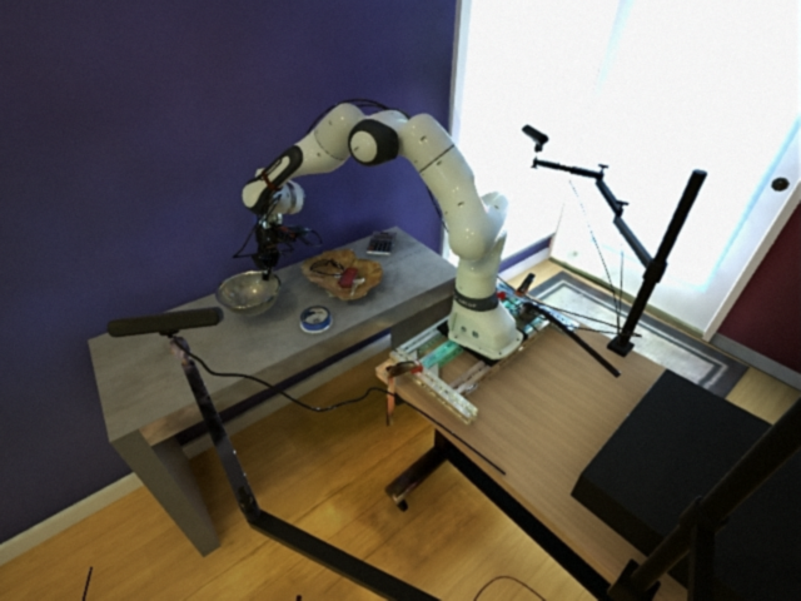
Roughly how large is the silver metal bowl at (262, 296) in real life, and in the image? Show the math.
True span ~ 19.8 cm
Edge pixels: (215, 292), (277, 292)
Apparent span = 277 - 215 = 62 px
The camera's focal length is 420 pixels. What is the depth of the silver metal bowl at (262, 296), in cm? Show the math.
Depth = focal length * true span / apparent span = 420 * 19.8 / 62 = 134.1 cm
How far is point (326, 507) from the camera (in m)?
1.648
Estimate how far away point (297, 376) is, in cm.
200.4
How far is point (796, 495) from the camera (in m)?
0.798
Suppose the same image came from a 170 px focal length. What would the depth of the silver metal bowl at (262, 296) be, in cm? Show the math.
Depth = focal length * true span / apparent span = 170 * 19.8 / 62 = 54.3 cm
